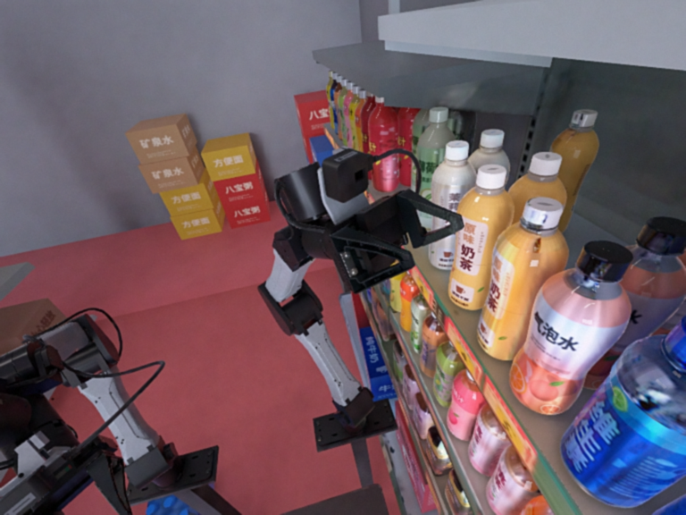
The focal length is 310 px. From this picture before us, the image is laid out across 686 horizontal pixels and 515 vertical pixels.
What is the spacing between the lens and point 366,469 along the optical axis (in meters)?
0.956

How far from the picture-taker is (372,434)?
779mm

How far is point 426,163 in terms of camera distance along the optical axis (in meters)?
0.556

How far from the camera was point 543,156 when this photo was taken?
1.230ft

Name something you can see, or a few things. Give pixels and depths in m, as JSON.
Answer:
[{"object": "drink bottle", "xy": [598, 316], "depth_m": 0.245}]

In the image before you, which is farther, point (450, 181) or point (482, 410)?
point (482, 410)

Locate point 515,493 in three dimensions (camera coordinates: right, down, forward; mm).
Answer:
(247, 337, 443)

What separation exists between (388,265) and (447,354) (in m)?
0.329

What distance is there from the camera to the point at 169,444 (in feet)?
2.270

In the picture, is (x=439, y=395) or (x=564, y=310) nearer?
(x=564, y=310)

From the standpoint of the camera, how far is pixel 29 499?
0.968 ft

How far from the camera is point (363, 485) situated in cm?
103.2

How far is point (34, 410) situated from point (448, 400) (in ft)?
2.194

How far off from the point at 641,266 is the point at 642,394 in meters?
0.119

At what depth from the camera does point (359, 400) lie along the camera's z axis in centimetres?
69.7

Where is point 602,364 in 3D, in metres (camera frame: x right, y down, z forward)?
(0.273, 0.112, 0.327)

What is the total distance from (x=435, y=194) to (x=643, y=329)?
11.06 inches

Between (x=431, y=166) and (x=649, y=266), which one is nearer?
(x=649, y=266)
